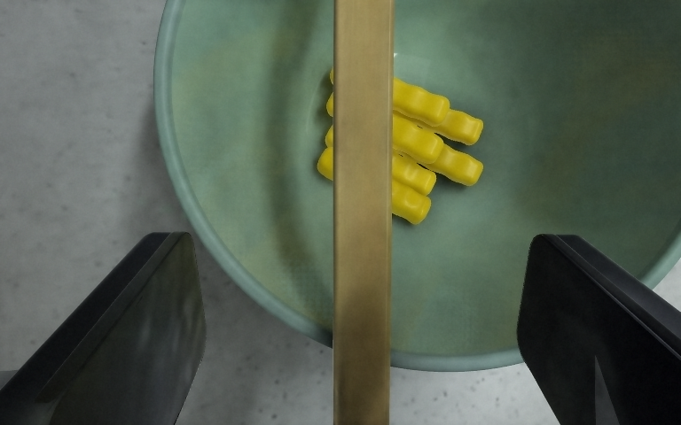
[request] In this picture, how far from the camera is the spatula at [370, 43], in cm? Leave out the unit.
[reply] 11.5
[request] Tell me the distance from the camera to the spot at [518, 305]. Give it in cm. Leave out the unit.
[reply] 13.9
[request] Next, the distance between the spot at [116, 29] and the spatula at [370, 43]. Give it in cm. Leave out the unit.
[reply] 16.3
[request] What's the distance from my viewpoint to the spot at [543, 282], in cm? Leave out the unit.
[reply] 6.2
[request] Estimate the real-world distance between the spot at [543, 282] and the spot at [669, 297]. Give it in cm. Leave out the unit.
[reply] 19.2
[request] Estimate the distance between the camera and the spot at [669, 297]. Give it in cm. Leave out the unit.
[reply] 20.3
